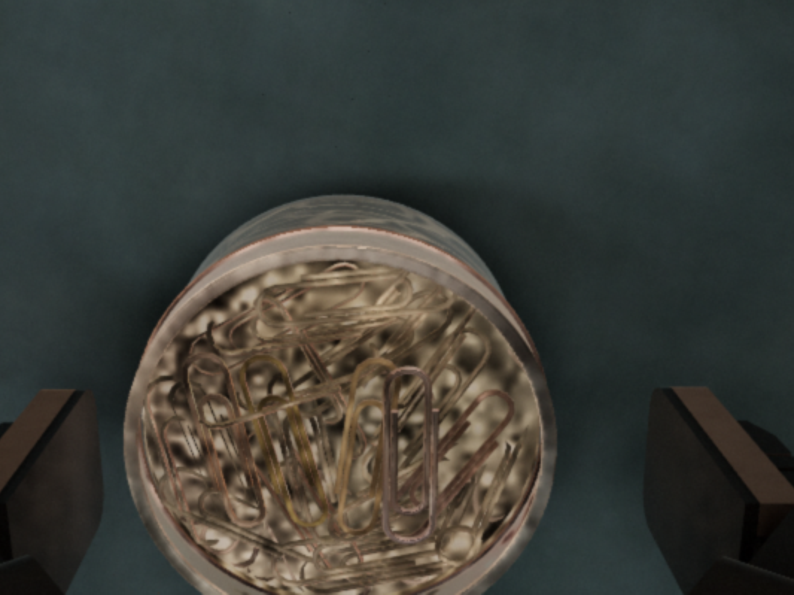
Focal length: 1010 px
How far from the tips of my gripper is the spot at 170,117? Measure in millimetres.
Answer:
59 mm
distance gripper fingertips→the spot at 526,325? Measure in millimetres.
Answer:
35 mm
